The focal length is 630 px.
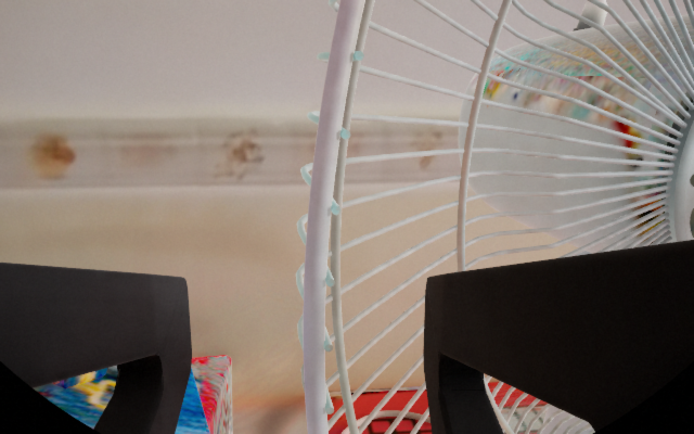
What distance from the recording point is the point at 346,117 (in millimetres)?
130

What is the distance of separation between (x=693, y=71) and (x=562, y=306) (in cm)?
20.5

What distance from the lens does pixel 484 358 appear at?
0.059 metres

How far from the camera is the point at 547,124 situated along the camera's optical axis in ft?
0.863

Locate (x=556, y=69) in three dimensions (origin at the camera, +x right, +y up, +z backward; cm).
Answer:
(8.8, 6.2, -26.7)

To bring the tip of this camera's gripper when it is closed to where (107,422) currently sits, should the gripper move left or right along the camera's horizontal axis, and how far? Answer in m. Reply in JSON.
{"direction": "left", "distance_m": 0.023}

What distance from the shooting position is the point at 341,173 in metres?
0.133

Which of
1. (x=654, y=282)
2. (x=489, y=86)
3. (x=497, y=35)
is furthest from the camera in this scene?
(x=489, y=86)

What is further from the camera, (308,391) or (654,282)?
(308,391)

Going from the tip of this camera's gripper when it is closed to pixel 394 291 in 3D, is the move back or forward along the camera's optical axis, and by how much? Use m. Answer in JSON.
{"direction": "forward", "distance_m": 0.066}

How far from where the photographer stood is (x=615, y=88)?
0.772 ft

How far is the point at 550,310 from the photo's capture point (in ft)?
0.139

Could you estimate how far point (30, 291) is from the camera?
5.0 cm

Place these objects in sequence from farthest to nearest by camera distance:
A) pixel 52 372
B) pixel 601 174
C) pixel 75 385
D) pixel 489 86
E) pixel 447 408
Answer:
pixel 75 385 > pixel 489 86 > pixel 601 174 > pixel 447 408 > pixel 52 372

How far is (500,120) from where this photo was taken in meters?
0.292

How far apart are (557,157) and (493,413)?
0.409 ft

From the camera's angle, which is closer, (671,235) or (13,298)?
(13,298)

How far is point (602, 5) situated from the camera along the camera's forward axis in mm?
183

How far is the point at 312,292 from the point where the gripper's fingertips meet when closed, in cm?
0.4

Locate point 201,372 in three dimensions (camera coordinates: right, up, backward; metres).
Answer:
(-0.158, -0.168, -0.686)

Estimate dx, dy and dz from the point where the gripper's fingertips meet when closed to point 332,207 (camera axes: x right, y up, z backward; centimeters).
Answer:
(0.4, 1.7, 0.2)

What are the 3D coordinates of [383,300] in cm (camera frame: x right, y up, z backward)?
(0.9, -2.1, -15.8)

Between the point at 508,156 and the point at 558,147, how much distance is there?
0.113ft

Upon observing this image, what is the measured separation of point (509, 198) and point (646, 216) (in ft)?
0.289

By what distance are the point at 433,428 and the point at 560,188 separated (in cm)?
19.6

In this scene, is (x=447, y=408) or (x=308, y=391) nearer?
(x=447, y=408)
